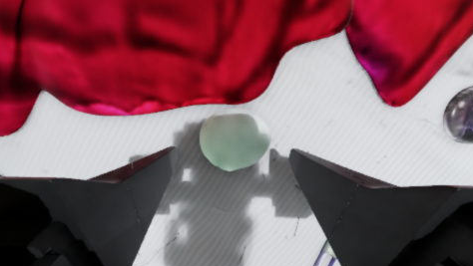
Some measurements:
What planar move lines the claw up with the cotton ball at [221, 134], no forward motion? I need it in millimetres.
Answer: 9 left, then 11 up
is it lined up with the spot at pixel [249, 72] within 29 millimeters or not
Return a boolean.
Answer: False
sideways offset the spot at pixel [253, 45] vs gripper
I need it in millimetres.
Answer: 17 right
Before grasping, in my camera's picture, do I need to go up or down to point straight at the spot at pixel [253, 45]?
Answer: up
